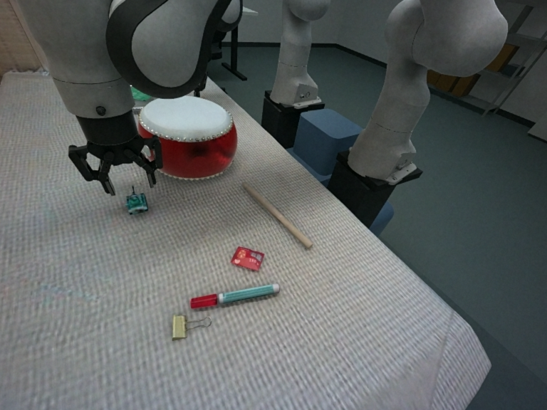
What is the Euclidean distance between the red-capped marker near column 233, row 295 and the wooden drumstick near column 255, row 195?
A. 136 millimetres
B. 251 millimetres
B.
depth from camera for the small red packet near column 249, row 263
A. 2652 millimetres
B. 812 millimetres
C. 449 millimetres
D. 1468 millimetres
C.
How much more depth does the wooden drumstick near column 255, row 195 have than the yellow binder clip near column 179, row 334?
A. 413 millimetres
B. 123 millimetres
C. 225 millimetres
C.
